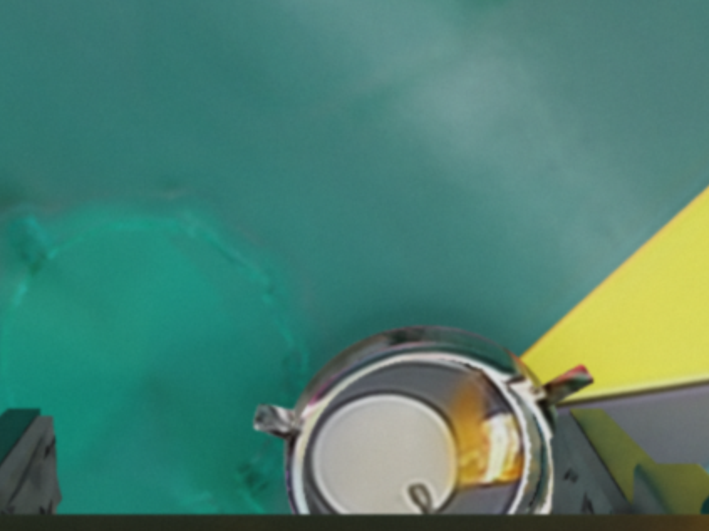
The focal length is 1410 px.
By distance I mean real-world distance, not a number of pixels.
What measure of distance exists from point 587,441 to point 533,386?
54mm

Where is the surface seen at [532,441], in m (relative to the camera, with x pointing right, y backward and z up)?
(0.031, -0.243, -0.030)

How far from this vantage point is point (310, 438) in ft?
0.794

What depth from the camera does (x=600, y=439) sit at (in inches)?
7.01

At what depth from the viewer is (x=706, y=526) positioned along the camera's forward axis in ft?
0.353

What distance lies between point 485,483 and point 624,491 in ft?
0.288

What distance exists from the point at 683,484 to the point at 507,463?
0.326 ft

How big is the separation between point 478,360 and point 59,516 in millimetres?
130

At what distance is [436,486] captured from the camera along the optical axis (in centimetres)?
24.5

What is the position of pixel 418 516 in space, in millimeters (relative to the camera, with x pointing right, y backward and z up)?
(5, -109, -20)

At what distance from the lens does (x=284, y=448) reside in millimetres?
242

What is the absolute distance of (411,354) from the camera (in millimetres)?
230

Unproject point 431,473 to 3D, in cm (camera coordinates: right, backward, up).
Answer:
(1.3, -24.4, -3.6)

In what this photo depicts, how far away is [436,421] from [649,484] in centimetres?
9.7

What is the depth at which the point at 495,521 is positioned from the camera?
0.355 feet

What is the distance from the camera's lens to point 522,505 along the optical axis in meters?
0.246

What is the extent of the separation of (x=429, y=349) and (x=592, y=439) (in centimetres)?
5.6

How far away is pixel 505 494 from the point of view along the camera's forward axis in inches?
9.67
